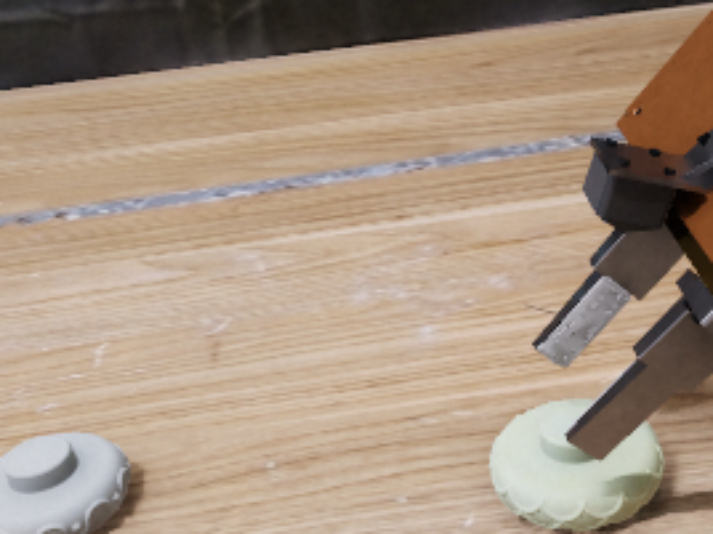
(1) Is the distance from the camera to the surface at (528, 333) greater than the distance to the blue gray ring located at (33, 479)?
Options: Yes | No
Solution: Yes
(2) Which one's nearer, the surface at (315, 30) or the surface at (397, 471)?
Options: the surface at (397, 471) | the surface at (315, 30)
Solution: the surface at (397, 471)
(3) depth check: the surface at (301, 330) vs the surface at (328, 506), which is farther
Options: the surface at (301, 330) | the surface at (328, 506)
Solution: the surface at (301, 330)
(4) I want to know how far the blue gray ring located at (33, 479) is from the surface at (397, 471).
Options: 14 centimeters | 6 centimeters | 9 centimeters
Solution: 14 centimeters
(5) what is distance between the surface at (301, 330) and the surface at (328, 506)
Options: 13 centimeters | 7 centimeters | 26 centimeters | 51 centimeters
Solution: 13 centimeters
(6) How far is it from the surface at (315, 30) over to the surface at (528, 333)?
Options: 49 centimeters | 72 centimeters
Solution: 49 centimeters
